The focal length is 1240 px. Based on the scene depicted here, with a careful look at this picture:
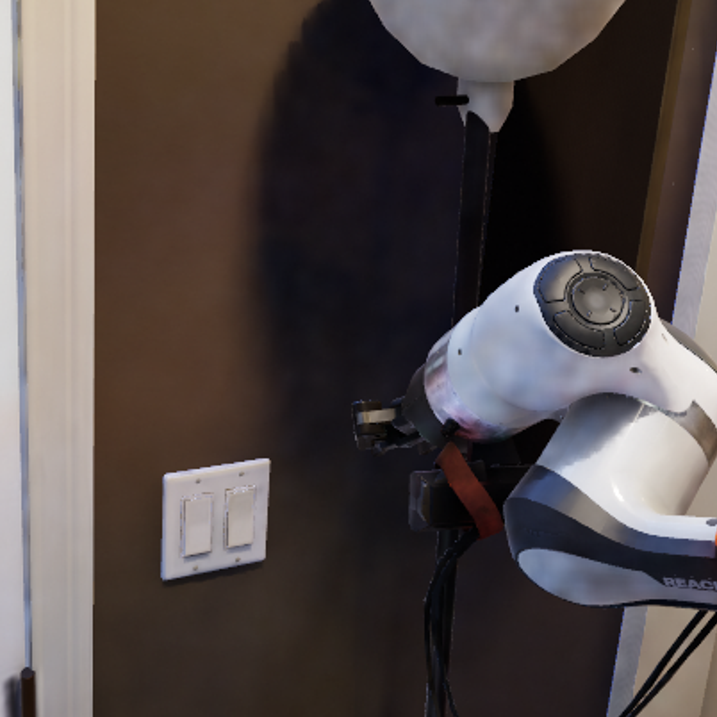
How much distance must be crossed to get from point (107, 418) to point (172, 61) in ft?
1.058

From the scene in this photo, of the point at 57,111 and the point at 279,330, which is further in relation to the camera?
the point at 279,330

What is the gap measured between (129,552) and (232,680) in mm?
211

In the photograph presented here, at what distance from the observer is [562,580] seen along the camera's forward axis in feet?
2.408

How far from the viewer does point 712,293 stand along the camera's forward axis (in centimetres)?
112.0

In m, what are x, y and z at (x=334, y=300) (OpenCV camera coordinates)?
(-0.024, -0.057, 1.214)

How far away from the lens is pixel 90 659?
3.888 ft

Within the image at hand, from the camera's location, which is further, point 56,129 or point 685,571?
point 56,129

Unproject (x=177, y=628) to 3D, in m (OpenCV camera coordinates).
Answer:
(-0.182, 0.272, 1.245)

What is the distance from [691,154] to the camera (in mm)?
1395

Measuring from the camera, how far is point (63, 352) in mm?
1074

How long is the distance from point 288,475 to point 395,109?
37.7 cm

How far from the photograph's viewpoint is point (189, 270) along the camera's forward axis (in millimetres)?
1124

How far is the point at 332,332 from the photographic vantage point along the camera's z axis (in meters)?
1.225

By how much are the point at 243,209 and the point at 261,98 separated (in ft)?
0.328

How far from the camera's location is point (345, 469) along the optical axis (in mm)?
1288

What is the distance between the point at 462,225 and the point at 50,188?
1.126ft

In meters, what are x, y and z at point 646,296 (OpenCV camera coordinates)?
(0.170, -0.036, 0.731)

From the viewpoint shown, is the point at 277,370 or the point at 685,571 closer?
the point at 685,571

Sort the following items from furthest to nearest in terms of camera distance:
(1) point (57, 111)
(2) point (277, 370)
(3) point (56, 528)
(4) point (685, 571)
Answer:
(2) point (277, 370)
(3) point (56, 528)
(1) point (57, 111)
(4) point (685, 571)

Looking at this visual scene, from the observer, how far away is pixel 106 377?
3.660 ft

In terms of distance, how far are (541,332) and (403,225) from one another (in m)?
0.525

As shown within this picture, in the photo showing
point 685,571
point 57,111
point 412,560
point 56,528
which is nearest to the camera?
point 685,571
